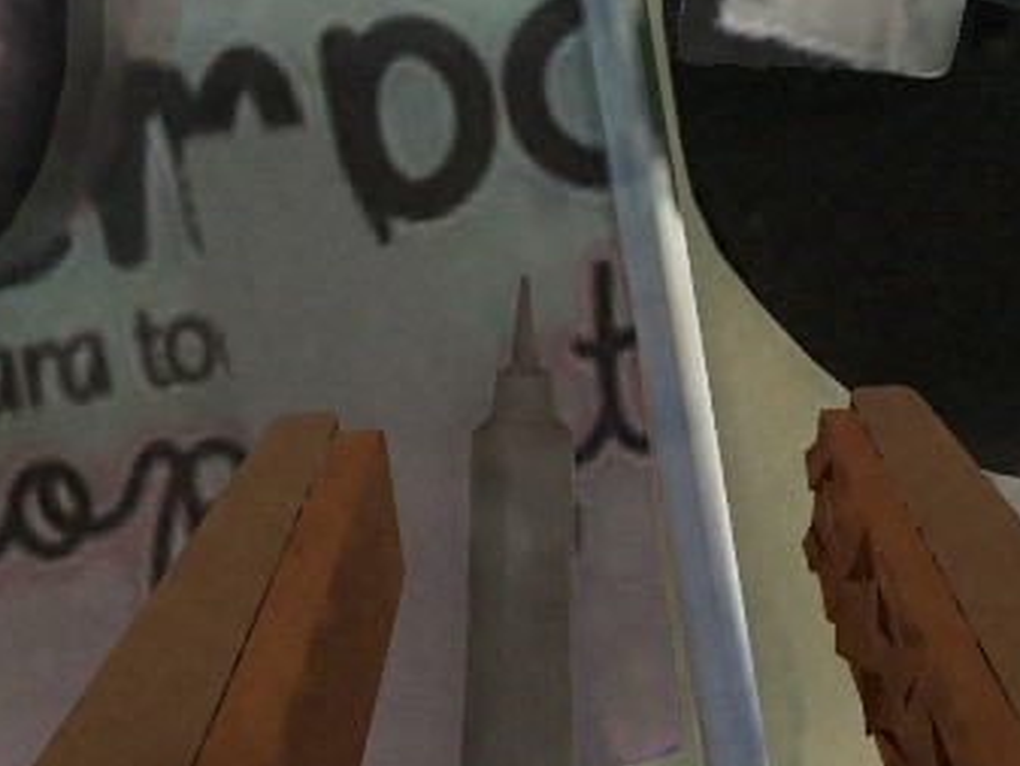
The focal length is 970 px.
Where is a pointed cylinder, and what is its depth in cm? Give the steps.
Position in the image: (513, 691)
Endpoints: (466, 570), (572, 570)
Apparent span = 572 - 466 = 106 px
True span ≈ 1.5 cm
Depth = focal length * true span / apparent span = 970 * 1.5 / 106 = 13.7 cm
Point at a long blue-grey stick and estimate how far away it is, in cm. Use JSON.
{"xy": [664, 334], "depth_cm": 14.4}
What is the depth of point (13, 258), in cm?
14.5
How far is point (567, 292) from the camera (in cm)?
14.9
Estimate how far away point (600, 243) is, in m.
0.15
